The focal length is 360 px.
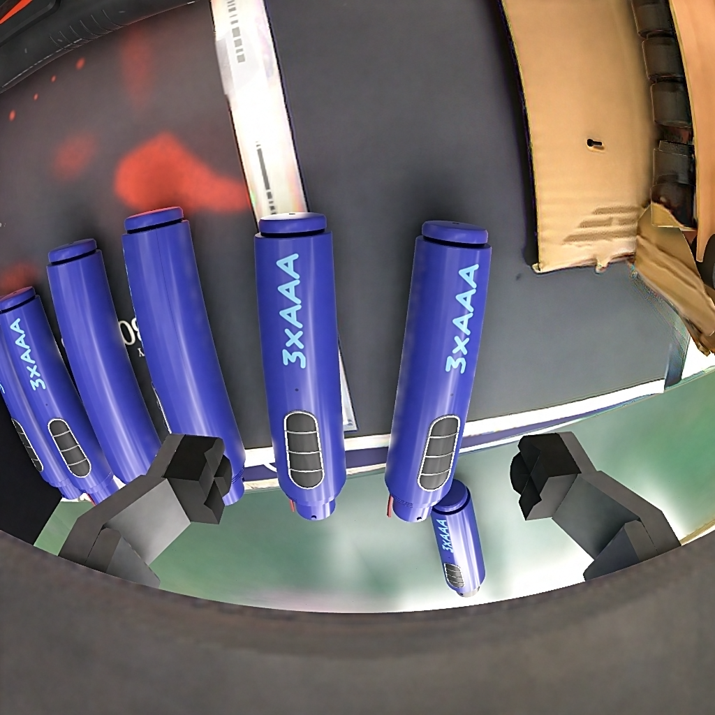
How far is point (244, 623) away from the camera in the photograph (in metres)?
0.038

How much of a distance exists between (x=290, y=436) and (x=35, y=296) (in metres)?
0.186

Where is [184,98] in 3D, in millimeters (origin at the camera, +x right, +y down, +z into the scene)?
(-79, -119, 121)

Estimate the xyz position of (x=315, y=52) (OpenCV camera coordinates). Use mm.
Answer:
(-18, -131, 114)

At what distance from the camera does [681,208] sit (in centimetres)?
10.8

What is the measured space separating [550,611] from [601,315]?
0.187 metres

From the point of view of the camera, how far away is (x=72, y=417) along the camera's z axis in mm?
184

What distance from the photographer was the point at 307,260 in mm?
131

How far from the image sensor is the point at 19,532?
0.170 meters

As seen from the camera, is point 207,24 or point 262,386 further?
point 262,386

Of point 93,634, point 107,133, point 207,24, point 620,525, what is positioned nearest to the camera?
point 93,634

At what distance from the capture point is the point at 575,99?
0.362ft

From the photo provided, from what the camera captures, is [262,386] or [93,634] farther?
[262,386]

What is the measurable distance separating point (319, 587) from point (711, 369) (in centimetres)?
45.3

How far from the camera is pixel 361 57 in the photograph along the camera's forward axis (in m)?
0.116

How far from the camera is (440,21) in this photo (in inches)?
4.12

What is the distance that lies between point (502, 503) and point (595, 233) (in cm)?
22.9
